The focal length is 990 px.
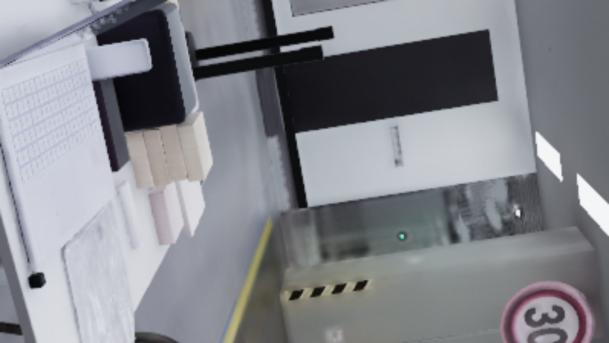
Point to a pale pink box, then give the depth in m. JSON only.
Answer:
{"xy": [164, 210], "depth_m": 1.768}

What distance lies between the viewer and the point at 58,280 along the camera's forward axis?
1254mm

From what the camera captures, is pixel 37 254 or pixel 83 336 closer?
pixel 37 254

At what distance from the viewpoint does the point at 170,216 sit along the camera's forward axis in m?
1.781

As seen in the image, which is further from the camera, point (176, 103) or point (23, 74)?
point (176, 103)

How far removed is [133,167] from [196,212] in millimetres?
385

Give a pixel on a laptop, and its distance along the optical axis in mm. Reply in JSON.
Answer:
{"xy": [68, 133], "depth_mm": 1335}

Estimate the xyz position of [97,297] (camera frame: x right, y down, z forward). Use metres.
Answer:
(-0.286, 0.173, 1.356)

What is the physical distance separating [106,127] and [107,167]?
0.220 feet

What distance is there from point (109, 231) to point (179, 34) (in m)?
0.390

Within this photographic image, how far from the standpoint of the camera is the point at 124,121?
1.615 m

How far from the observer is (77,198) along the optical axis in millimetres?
1333

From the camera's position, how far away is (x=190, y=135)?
5.477 ft

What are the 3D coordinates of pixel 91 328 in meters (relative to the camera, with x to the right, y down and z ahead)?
(-0.285, 0.209, 1.316)

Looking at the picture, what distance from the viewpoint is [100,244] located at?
1.420 metres

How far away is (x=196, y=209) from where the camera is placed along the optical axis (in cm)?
206.1

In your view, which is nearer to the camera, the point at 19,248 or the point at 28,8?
the point at 19,248

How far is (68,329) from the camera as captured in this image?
125.9cm

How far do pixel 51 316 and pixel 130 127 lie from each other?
18.88 inches
